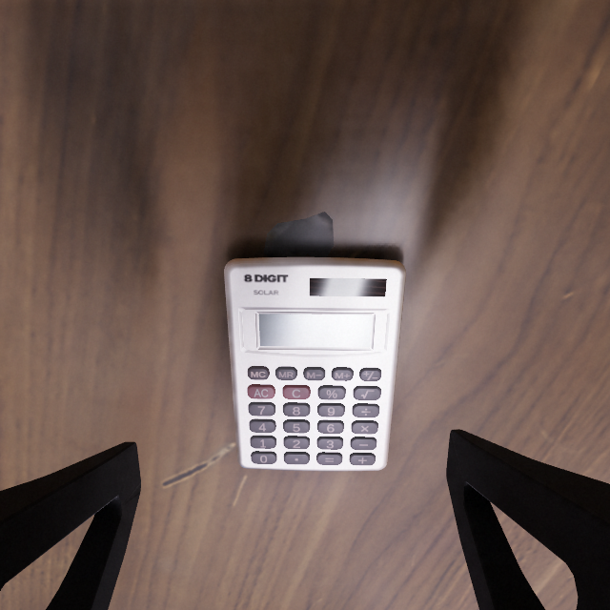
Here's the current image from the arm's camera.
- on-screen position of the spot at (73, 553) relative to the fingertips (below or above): below
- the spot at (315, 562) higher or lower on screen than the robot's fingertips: lower
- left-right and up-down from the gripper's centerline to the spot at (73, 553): 0.100 m left; 0.103 m down
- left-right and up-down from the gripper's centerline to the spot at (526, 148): 0.067 m right; 0.073 m up
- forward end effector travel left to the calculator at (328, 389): 0.051 m
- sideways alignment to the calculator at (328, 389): 0.011 m right
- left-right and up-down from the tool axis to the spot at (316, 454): 0.007 m right; 0.038 m down
